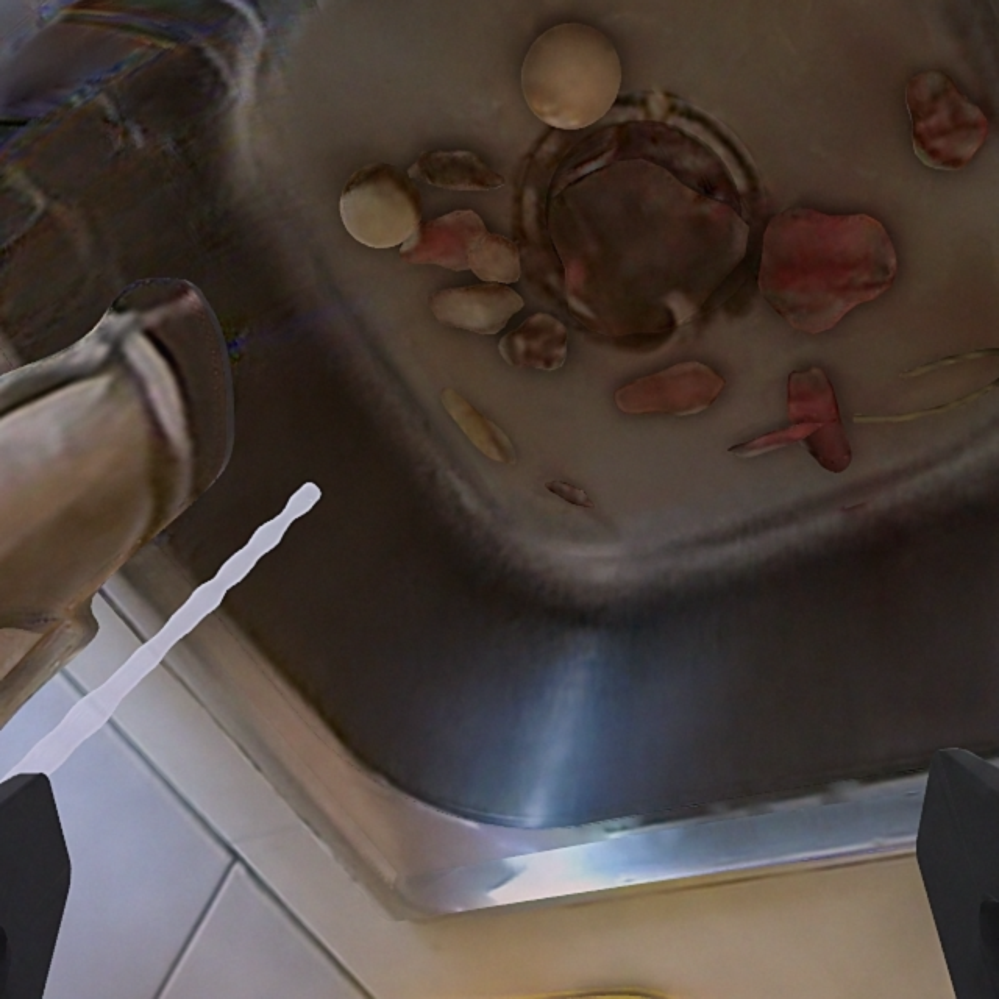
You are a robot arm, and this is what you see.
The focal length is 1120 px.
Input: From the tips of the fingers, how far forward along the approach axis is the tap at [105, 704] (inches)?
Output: 3.7 in forward.
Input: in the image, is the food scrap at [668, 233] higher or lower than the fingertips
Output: Higher.
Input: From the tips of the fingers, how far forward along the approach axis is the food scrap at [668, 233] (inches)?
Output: 16.4 in forward.
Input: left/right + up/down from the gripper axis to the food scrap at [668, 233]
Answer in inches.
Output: 3.2 in right, then 1.4 in down.
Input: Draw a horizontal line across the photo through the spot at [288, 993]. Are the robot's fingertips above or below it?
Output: Above.
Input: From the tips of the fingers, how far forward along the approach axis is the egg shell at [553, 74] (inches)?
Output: 15.6 in forward.
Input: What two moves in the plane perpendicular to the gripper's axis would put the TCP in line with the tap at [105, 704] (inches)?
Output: 3.0 in left, then 2.2 in down.
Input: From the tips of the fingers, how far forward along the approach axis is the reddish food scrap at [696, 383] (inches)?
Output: 16.5 in forward.
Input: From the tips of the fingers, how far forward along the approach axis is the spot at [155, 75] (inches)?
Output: 15.3 in forward.
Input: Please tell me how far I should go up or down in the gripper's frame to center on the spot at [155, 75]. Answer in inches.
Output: 1.3 in up.
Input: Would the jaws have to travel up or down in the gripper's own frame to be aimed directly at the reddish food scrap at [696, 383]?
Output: Down.
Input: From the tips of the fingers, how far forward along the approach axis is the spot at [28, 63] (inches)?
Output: 11.6 in forward.
